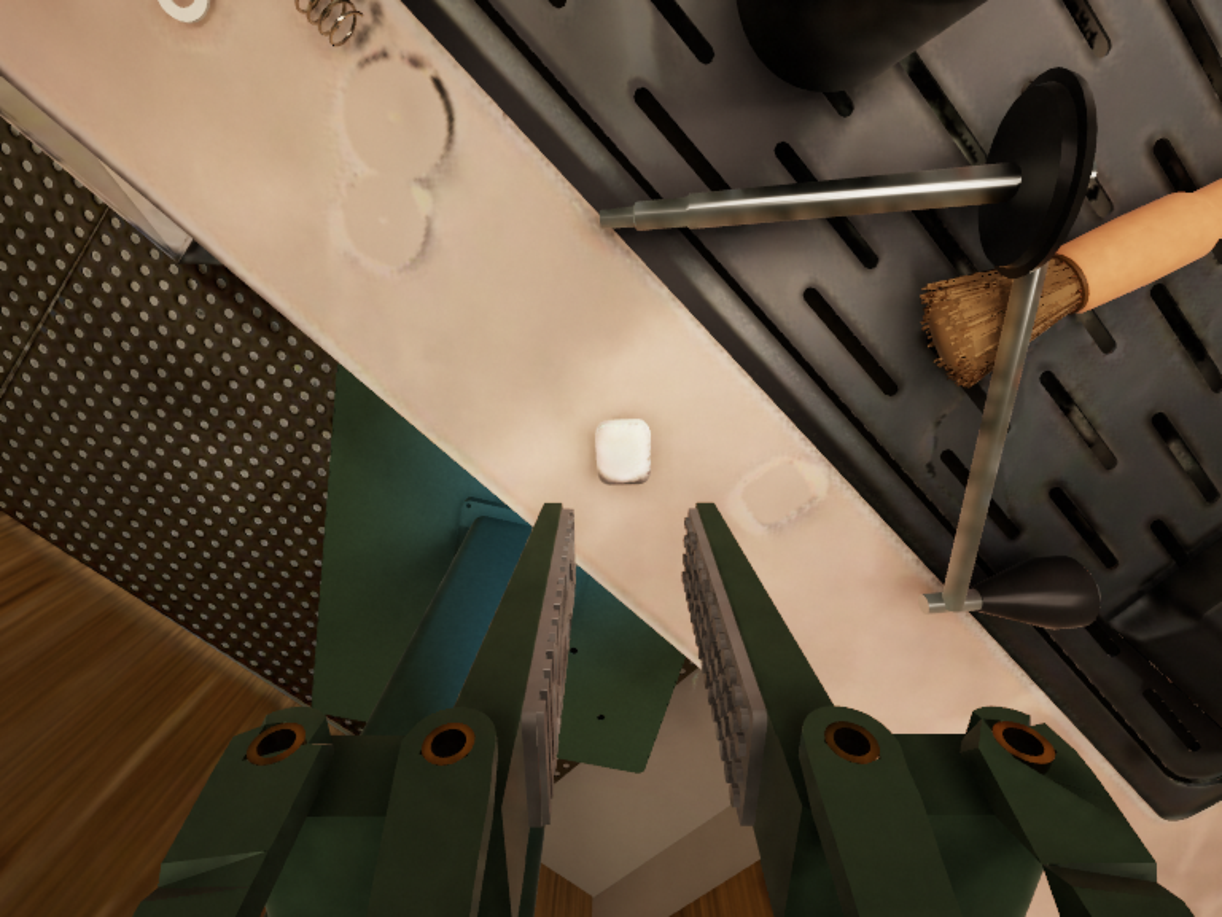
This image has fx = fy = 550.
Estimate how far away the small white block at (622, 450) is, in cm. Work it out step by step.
Real size: about 2.1 cm
Opposite edges: (622, 419), (622, 485)
Size in pixels = 485 - 419 = 66 px
Distance from the camera = focal length * real size / size in pixels = 550 * 2.1 / 66 = 17.5 cm
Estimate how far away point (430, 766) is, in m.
0.061
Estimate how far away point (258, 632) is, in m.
1.196
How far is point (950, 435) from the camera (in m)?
0.176
